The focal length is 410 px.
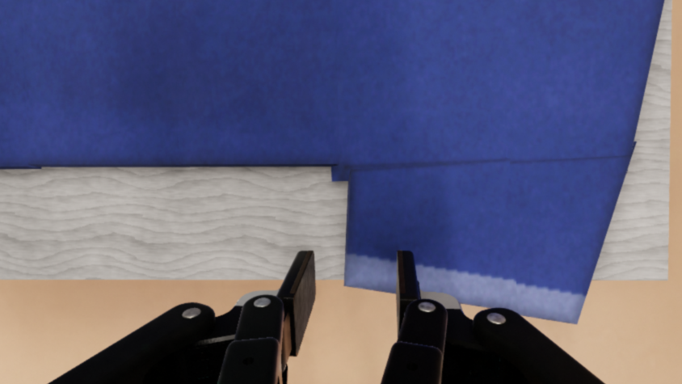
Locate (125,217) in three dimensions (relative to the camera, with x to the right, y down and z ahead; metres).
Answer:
(-0.102, 0.012, 0.203)

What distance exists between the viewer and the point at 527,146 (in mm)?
173

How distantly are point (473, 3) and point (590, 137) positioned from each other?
0.252 feet

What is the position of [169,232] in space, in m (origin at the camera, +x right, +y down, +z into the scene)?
(-0.081, 0.019, 0.201)

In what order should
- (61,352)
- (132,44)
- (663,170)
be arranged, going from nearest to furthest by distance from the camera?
1. (663,170)
2. (132,44)
3. (61,352)

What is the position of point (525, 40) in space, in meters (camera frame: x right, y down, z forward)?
(0.080, -0.065, 0.171)

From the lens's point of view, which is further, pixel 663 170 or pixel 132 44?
pixel 132 44

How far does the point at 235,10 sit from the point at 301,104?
0.052 metres

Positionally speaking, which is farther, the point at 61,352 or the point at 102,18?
the point at 61,352

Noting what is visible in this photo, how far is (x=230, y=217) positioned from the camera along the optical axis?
0.645 feet

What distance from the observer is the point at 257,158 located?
0.619ft

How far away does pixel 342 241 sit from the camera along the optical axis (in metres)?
0.191

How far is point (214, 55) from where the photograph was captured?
18.8 cm

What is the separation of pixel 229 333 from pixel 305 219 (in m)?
0.081

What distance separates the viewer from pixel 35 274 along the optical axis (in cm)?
21.1

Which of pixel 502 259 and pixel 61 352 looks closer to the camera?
pixel 502 259

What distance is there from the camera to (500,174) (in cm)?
17.5

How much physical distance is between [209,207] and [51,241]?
81mm

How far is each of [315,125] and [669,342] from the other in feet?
0.848

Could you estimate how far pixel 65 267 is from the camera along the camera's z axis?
0.208 m

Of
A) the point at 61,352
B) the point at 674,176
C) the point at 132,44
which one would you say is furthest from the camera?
the point at 61,352

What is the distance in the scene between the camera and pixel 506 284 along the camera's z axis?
17.8cm

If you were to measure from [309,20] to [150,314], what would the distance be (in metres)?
0.223
